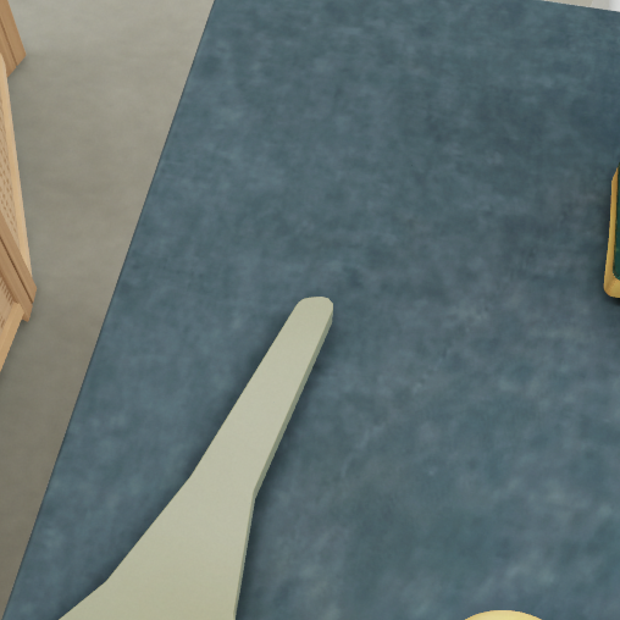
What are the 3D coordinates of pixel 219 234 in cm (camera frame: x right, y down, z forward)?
(-7.2, -5.9, 78.9)

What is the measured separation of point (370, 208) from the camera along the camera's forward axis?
0.802m

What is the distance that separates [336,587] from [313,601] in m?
0.018

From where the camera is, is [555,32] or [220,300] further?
[555,32]

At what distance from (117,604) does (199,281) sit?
253 millimetres

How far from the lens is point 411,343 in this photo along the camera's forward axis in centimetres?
74.6

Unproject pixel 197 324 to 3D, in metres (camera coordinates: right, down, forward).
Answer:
(-0.085, 0.011, 0.752)

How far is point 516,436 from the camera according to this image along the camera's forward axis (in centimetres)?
71.3

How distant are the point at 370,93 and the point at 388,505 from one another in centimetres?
36.0

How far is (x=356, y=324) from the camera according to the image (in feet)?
2.472

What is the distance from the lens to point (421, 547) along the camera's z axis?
0.675 meters

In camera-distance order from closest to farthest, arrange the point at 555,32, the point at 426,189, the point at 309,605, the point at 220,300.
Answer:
the point at 309,605
the point at 220,300
the point at 426,189
the point at 555,32

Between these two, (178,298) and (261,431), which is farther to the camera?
(178,298)

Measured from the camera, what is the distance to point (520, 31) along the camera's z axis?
892mm

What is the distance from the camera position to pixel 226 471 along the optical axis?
2.214 ft

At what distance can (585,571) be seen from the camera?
66.9cm

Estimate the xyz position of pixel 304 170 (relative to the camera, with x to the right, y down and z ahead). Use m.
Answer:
(-0.005, -0.114, 0.819)

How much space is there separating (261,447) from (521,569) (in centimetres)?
19.1

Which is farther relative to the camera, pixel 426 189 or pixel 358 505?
pixel 426 189

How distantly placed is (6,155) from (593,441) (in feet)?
3.921

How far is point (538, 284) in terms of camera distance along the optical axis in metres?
0.771

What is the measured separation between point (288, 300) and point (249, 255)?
0.165 feet

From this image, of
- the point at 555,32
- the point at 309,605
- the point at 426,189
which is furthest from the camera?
the point at 555,32
